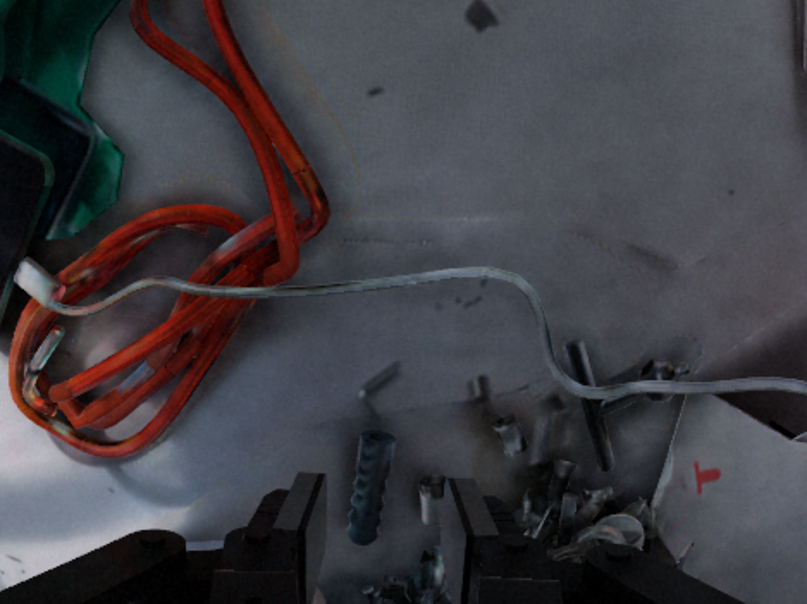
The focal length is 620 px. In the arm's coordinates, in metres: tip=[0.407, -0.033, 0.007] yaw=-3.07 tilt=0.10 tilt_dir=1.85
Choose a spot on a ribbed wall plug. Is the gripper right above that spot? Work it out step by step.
Ribbed wall plug: pixel (377, 444)
Where the gripper would land: (381, 420)
Offset right in the picture: about -0.001 m
Offset up in the picture: about -0.004 m
Picture right, in the arm's axes = (cos(yaw), sin(yaw)) = (cos(-3.07), sin(-3.07)) = (-0.997, -0.072)
Picture up, in the arm's axes = (-sin(yaw), cos(yaw)) = (0.072, -0.997)
Move = offset right * picture right + offset up * picture up = -0.001 * (-0.997, -0.072) + (-0.004) * (0.072, -0.997) = (0.001, 0.004) m
Target = tip + move = (0.407, -0.033) + (0.001, 0.004) = (0.408, -0.029) m
Length of the move = sqrt(0.001^2 + 0.004^2) = 0.004 m
Lined up (within 0.02 m)? 0.004 < 0.02, so yes
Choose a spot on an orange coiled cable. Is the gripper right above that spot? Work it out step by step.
Orange coiled cable: pixel (197, 222)
Where the gripper would land: (381, 420)
Offset right in the picture: about -0.062 m
Offset up in the picture: about 0.068 m
Picture right, in the arm's axes = (cos(yaw), sin(yaw)) = (cos(-3.07), sin(-3.07)) = (-0.997, -0.072)
Picture up, in the arm's axes = (-sin(yaw), cos(yaw)) = (0.072, -0.997)
Move = offset right * picture right + offset up * picture up = -0.062 * (-0.997, -0.072) + 0.068 * (0.072, -0.997) = (0.067, -0.063) m
Target = tip + move = (0.407, -0.033) + (0.067, -0.063) = (0.474, -0.096) m
Length of the move = sqrt(0.067^2 + (-0.063)^2) = 0.092 m
Lined up (within 0.02 m)? 0.092 >= 0.02, so no
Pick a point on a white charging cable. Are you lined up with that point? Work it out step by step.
White charging cable: pixel (52, 286)
Where the gripper would land: (381, 420)
Offset right in the picture: about -0.111 m
Offset up in the picture: about 0.046 m
Picture right, in the arm's axes = (cos(yaw), sin(yaw)) = (cos(-3.07), sin(-3.07)) = (-0.997, -0.072)
Picture up, in the arm's axes = (-sin(yaw), cos(yaw)) = (0.072, -0.997)
Move = offset right * picture right + offset up * picture up = -0.111 * (-0.997, -0.072) + 0.046 * (0.072, -0.997) = (0.114, -0.038) m
Target = tip + move = (0.407, -0.033) + (0.114, -0.038) = (0.521, -0.071) m
Length of the move = sqrt(0.114^2 + (-0.038)^2) = 0.120 m
Lined up (within 0.02 m)? 0.120 >= 0.02, so no
